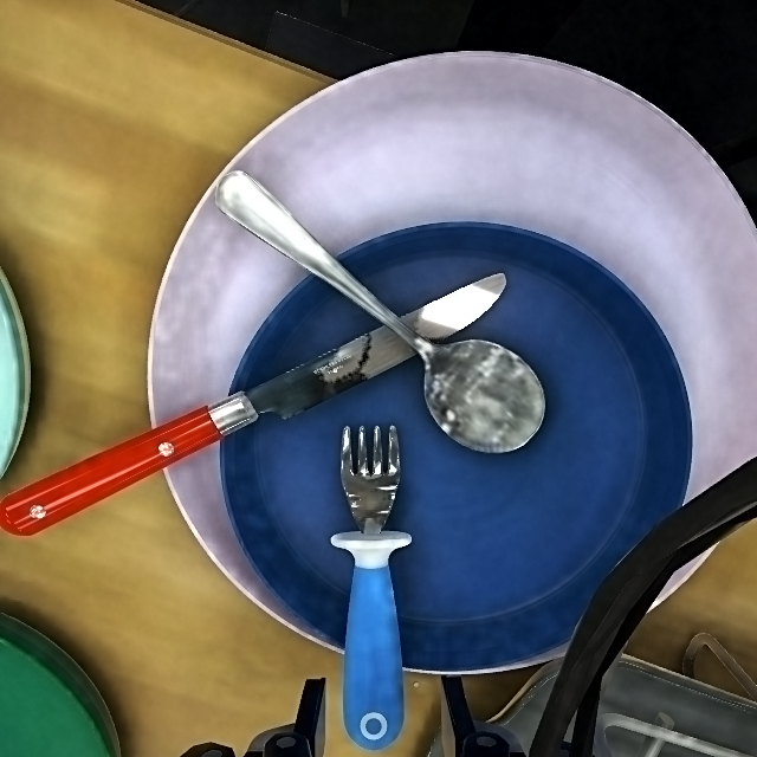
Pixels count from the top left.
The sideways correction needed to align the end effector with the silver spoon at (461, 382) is 3.2 centimeters right.
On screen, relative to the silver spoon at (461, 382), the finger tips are lower.
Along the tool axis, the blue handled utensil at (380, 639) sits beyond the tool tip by 2.2 centimeters.
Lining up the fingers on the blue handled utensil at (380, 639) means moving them 0.2 centimeters left and 1.5 centimeters up.
